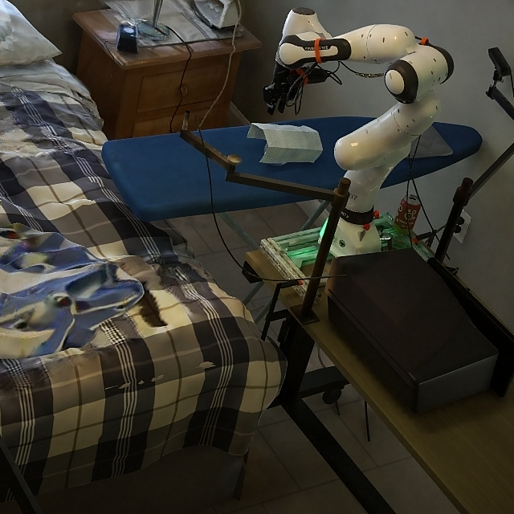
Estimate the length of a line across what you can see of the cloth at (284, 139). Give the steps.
Real size ≈ 12.2 cm
Edges: (284, 125), (284, 163)
Size in the image = 163 − 125 = 38 px
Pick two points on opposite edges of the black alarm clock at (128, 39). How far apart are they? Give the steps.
Real size ≈ 8.1 cm
Edges: (116, 39), (137, 39)
Size in the image = 137 − 116 = 21 px
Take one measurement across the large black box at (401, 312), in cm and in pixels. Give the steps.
Real size ≈ 53.0 cm
Edges: (345, 256), (480, 391)
Size in the image = √((480 − 345)² + (391 − 256)²) = 191 px
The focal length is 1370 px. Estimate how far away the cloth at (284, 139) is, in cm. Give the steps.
Distance from the camera = focal length × real size ÷ size in the image = 1370 × 12.2 ÷ 38 = 439.8 cm
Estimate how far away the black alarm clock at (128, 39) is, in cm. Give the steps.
Distance from the camera = focal length × real size ÷ size in the image = 1370 × 8.1 ÷ 21 = 528.4 cm
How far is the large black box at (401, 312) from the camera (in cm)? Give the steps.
Distance from the camera = focal length × real size ÷ size in the image = 1370 × 53.0 ÷ 191 = 380.2 cm
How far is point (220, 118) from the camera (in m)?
5.640
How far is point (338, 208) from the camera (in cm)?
368.6
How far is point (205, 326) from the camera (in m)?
3.926
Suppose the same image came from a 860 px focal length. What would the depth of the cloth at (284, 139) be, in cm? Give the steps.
Distance from the camera = focal length × real size ÷ size in the image = 860 × 12.2 ÷ 38 = 276.1 cm
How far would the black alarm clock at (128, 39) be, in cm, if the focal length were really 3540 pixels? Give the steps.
Distance from the camera = focal length × real size ÷ size in the image = 3540 × 8.1 ÷ 21 = 1365.4 cm
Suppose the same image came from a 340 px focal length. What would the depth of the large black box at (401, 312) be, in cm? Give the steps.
Distance from the camera = focal length × real size ÷ size in the image = 340 × 53.0 ÷ 191 = 94.3 cm
